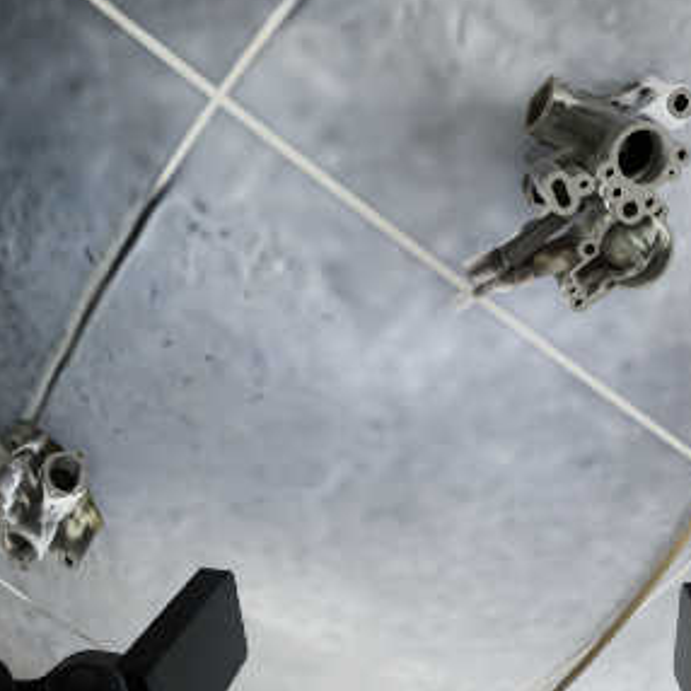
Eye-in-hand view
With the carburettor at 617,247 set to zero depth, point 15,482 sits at 6.4 cm.
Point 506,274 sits 29.4 cm from the camera.
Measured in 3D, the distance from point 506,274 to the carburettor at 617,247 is 5.9 cm.
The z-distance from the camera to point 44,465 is 37.6 cm.
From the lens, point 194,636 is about 11.1 cm away.
